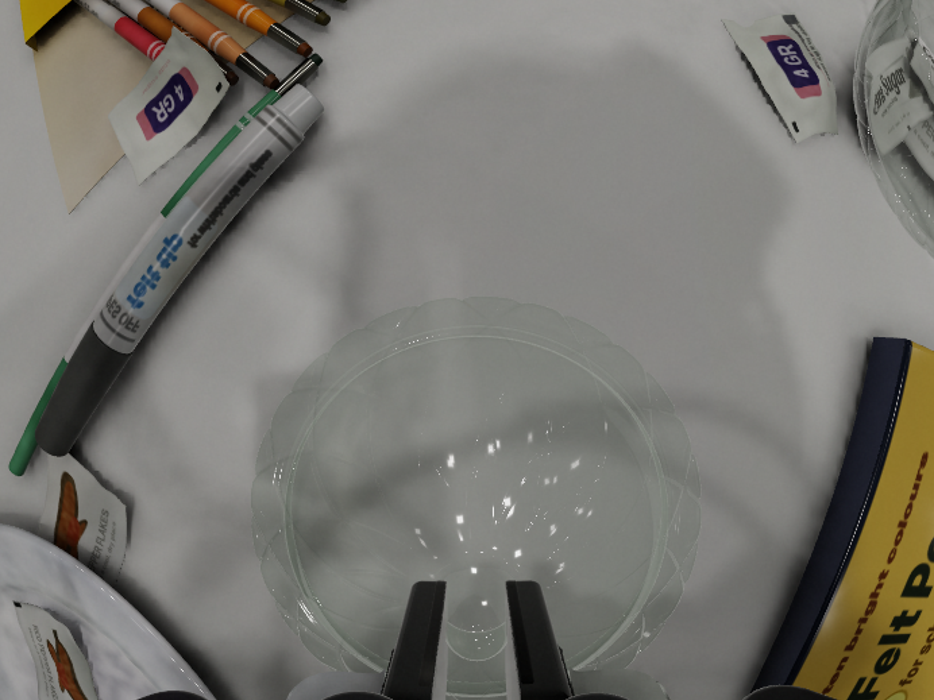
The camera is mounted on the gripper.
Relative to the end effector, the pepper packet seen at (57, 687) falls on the left.
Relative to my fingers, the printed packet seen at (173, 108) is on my left.
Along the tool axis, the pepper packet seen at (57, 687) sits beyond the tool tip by 47 mm.
